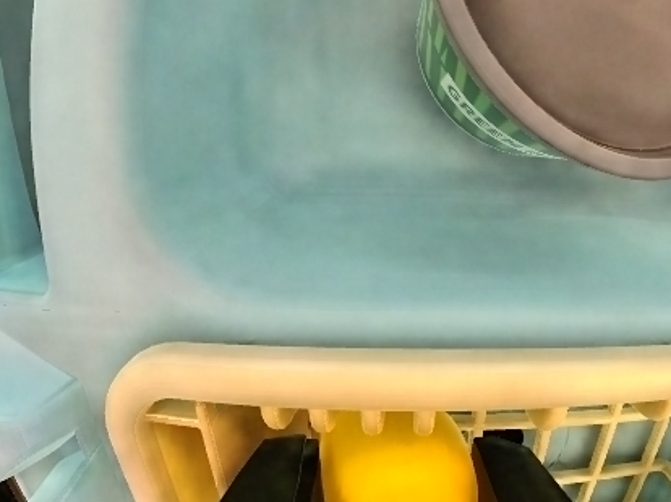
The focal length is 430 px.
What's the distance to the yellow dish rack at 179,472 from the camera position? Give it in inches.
Roughly 3.3 in from the viewpoint.

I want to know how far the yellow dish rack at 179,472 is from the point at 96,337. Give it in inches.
approx 1.4 in

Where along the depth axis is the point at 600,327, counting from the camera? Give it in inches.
It's about 2.5 in away.

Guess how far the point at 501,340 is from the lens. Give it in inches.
About 2.6 in.

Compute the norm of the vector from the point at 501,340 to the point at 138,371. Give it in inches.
It comes to 2.4 in.

